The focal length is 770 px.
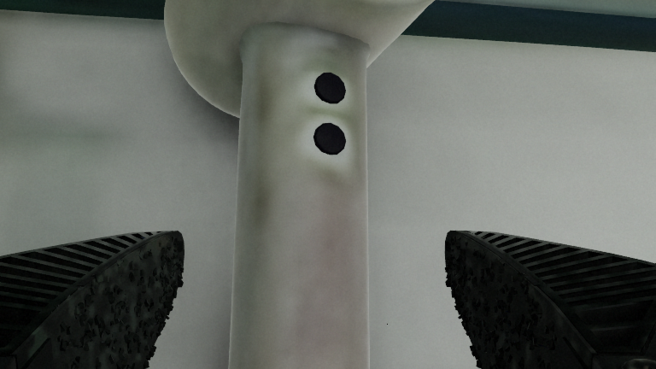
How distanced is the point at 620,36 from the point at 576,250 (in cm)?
28.0

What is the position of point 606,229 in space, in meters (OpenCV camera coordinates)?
(0.109, 0.018, 0.301)

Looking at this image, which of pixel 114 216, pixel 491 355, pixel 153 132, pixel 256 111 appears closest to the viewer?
pixel 491 355

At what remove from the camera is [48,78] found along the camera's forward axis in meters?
0.298

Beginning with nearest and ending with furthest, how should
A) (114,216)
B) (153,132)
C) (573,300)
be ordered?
(573,300), (114,216), (153,132)

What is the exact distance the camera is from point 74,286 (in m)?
0.107

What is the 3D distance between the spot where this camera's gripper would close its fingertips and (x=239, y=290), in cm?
5.1

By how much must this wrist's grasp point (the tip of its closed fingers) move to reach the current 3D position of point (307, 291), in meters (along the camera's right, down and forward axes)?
(-0.002, 0.013, 0.036)

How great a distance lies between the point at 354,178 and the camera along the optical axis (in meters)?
0.214

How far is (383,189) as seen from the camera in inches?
11.57

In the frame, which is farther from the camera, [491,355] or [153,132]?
[153,132]

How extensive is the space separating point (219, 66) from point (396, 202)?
8.6cm

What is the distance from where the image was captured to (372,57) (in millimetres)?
253

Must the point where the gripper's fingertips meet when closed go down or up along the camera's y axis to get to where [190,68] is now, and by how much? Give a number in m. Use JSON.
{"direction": "up", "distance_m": 0.055}

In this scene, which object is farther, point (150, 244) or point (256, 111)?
point (256, 111)

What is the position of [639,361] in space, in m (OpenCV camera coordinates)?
(0.034, 0.019, 0.084)

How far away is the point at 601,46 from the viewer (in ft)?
1.206

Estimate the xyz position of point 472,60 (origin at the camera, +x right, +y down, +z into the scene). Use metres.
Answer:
(0.065, -0.056, 0.345)

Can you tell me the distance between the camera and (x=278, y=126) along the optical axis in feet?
0.701

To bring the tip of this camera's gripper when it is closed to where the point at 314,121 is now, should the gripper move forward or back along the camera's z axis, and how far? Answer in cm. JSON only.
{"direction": "forward", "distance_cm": 5.3}

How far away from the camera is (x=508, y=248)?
0.420ft

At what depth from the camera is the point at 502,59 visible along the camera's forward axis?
0.349m

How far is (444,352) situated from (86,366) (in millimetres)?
169

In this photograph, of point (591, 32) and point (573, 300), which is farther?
point (591, 32)

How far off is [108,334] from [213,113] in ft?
0.632

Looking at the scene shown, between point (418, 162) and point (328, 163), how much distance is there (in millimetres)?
101

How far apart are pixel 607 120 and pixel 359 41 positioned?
157 millimetres
